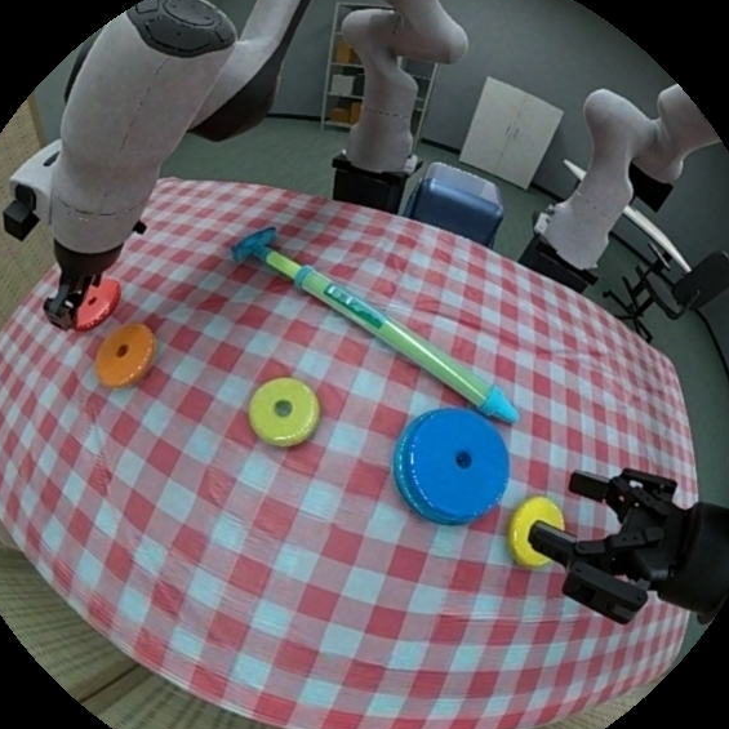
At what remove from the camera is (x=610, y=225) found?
0.42 m

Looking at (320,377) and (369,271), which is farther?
(369,271)

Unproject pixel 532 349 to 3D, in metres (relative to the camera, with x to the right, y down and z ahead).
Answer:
(0.237, -0.023, 0.375)

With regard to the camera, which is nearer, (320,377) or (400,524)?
(400,524)

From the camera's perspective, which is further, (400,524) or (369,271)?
(369,271)

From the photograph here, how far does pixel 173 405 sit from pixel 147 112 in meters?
0.26

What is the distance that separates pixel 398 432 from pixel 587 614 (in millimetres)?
335

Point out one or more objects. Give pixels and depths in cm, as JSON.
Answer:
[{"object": "yellow green disc", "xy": [294, 400], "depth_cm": 26.8}, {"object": "orange disc", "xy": [124, 368], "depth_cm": 25.2}, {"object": "long green toy", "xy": [316, 284], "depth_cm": 33.5}, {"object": "blue disc", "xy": [459, 427], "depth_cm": 26.4}, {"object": "teal disc", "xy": [408, 493], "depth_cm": 23.9}]

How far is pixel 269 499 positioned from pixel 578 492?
0.28 meters

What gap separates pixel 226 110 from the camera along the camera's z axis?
0.16 meters

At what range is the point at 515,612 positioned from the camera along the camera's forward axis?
19.4 cm

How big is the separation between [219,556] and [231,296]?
294 mm

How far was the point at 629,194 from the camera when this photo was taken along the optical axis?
0.35 metres

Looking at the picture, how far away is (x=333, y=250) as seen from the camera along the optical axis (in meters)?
0.41

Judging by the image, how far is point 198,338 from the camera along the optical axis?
0.996 feet

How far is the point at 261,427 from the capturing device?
0.817 ft

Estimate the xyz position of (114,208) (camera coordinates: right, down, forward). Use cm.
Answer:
(-16.2, -10.4, 12.6)

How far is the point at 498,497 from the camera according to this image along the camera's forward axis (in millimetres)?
233
